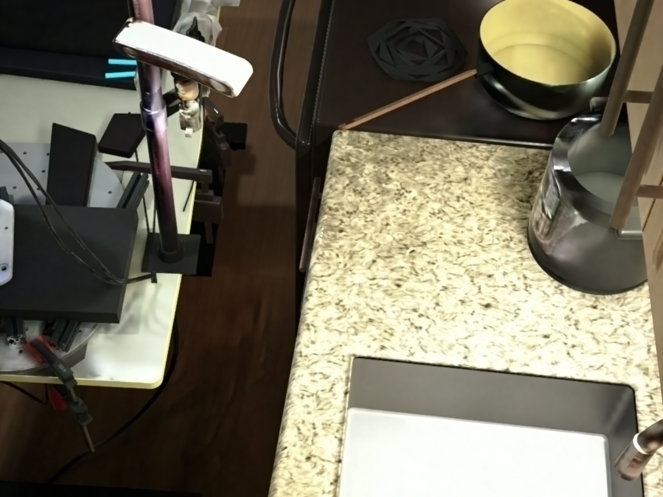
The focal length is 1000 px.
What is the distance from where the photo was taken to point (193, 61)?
3.877 ft

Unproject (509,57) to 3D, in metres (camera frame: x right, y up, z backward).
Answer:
(0.307, 0.329, -1.725)

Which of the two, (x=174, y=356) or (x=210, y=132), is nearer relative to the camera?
(x=174, y=356)

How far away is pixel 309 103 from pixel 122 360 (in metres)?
0.554

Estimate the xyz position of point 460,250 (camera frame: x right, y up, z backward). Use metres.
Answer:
(0.191, -0.003, -1.492)

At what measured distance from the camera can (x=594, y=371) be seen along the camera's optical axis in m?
1.370

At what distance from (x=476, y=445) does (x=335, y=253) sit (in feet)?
1.139

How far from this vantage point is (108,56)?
1866mm

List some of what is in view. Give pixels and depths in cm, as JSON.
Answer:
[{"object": "saucepan", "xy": [551, 73], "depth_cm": 170.3}]

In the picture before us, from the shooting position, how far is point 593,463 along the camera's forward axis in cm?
144.7

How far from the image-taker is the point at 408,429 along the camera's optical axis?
1.472 m

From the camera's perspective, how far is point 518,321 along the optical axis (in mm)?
1417

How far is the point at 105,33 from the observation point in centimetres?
178.9

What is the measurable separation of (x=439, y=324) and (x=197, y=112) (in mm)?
448

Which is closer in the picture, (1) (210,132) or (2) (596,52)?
(2) (596,52)

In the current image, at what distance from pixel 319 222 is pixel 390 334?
22.8 cm

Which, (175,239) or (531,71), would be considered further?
(531,71)

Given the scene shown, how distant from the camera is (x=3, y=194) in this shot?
1642mm
